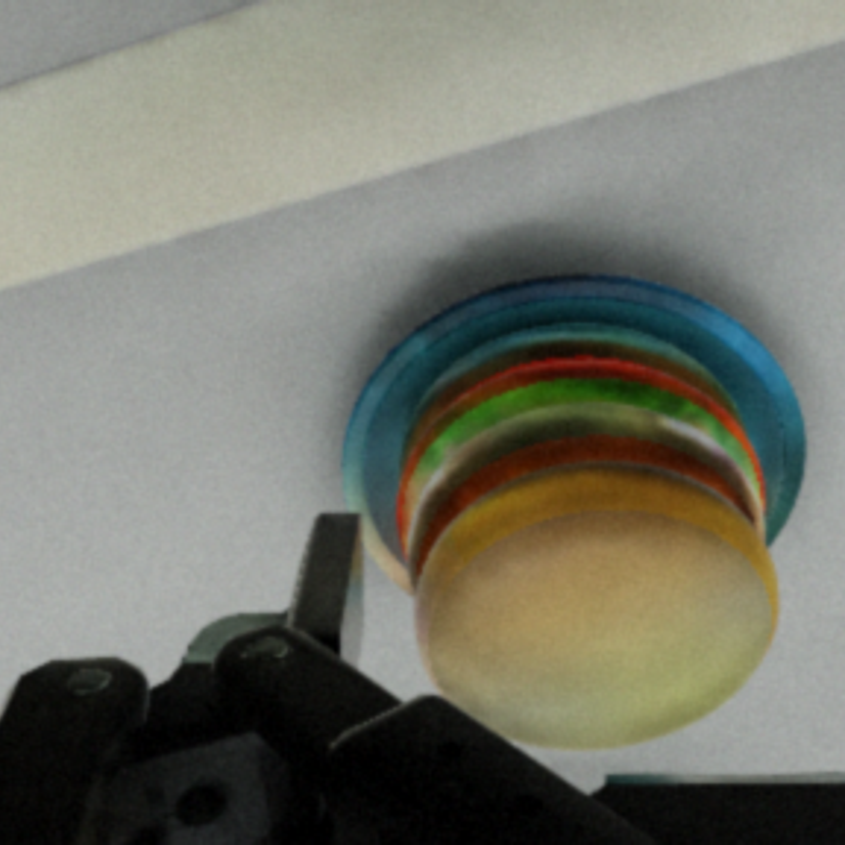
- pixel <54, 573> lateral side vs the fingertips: Left
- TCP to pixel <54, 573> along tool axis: 7.6 cm
